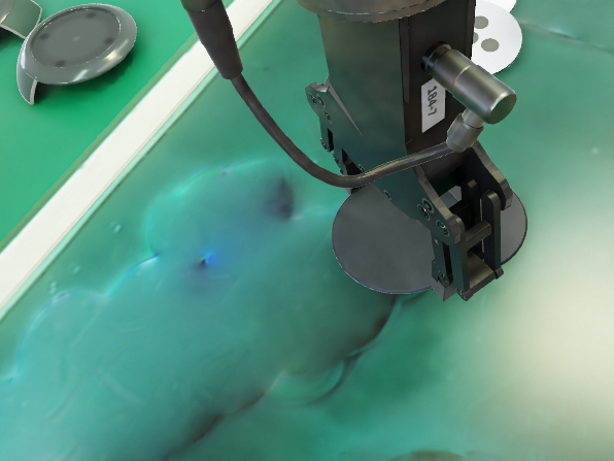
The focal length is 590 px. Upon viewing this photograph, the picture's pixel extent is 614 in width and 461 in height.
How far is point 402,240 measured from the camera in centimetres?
27.3

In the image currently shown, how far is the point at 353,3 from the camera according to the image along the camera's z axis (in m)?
0.136

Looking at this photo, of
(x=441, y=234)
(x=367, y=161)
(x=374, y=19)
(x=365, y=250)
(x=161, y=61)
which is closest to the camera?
(x=374, y=19)

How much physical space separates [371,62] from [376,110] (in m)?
0.021

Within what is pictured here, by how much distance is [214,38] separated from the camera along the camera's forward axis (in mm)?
138

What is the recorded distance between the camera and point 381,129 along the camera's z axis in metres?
0.196

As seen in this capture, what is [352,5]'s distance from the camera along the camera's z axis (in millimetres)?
137

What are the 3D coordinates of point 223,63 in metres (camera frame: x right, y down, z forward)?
(-0.021, -0.041, 0.144)

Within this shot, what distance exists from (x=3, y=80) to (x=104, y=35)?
92 millimetres

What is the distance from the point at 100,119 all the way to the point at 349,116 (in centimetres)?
25.0

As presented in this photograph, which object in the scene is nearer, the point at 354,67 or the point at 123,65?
the point at 354,67

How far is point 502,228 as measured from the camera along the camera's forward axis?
31.1cm

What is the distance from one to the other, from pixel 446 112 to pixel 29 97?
341mm

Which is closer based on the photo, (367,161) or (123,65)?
(367,161)

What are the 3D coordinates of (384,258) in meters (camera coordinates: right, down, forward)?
(0.035, 0.013, 0.270)

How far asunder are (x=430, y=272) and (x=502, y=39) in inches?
7.52

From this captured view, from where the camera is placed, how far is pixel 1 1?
1.497 ft

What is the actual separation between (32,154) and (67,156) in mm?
28

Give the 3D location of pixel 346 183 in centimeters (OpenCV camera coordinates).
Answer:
(1.1, -1.3, 16.5)

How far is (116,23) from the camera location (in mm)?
431

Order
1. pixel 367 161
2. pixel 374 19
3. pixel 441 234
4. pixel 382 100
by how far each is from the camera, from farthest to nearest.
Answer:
1. pixel 367 161
2. pixel 441 234
3. pixel 382 100
4. pixel 374 19

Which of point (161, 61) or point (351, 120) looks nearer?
point (351, 120)

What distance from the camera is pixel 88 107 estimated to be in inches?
16.20
